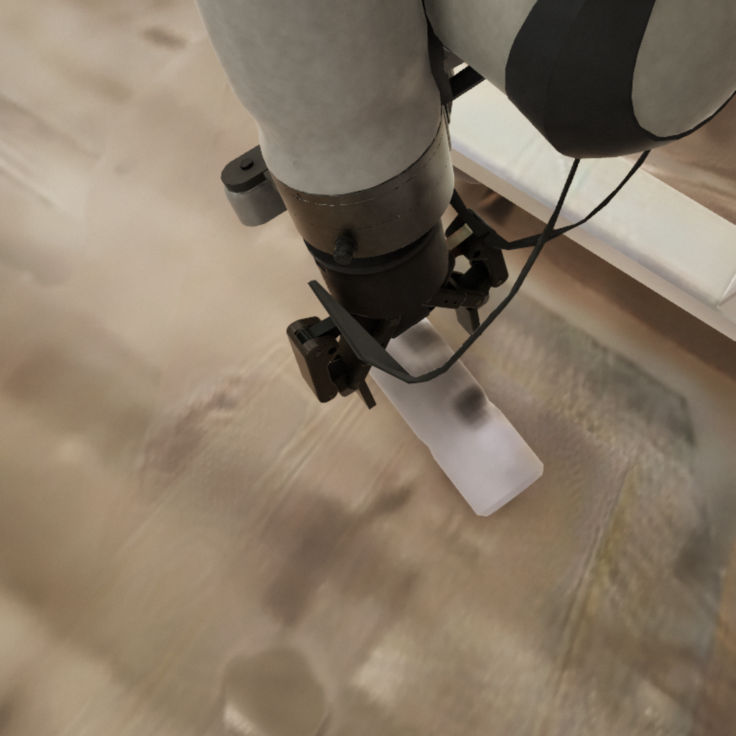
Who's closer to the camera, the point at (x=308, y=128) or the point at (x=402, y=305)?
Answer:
the point at (x=308, y=128)
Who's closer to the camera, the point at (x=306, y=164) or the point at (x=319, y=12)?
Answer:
the point at (x=319, y=12)
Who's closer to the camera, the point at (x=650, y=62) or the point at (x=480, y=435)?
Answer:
the point at (x=650, y=62)
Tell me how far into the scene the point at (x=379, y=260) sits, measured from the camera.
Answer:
about 391 millimeters
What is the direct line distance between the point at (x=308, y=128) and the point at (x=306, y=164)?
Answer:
about 23 millimeters
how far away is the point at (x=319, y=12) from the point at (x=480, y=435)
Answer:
about 337 millimeters
